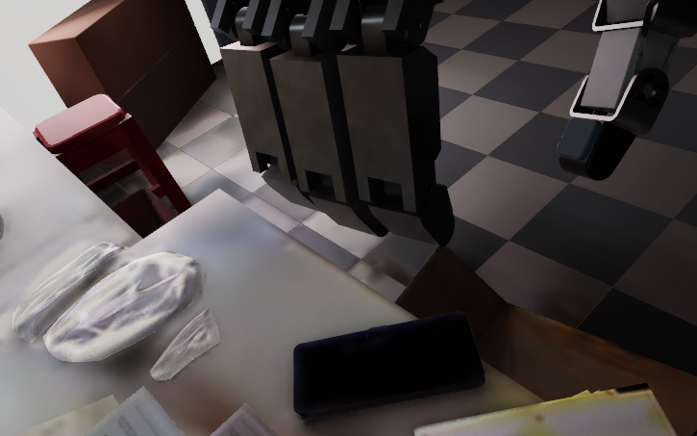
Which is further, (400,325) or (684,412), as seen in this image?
(684,412)

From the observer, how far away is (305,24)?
19.3 centimetres

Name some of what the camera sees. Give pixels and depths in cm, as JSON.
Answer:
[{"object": "black phone", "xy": [435, 343], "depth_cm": 50.4}]

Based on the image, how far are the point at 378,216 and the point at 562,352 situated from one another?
3.141 feet

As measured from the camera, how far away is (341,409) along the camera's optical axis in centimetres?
47.9

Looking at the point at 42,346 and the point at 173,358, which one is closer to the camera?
the point at 173,358

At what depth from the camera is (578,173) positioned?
0.863 ft

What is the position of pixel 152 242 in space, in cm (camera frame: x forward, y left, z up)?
(75.1, 27.0, -3.3)

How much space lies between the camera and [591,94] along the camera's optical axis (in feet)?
0.867

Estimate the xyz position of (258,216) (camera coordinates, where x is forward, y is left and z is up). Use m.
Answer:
(0.741, 0.122, 0.002)

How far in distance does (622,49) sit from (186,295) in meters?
0.522

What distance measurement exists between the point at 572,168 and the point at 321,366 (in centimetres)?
32.3

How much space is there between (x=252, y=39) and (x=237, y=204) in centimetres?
56.5

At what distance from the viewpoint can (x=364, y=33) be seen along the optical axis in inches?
7.32

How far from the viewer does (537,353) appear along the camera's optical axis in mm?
1111

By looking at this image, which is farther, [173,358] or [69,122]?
[69,122]

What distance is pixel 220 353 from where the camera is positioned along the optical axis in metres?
0.571

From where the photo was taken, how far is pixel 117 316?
62.1 centimetres
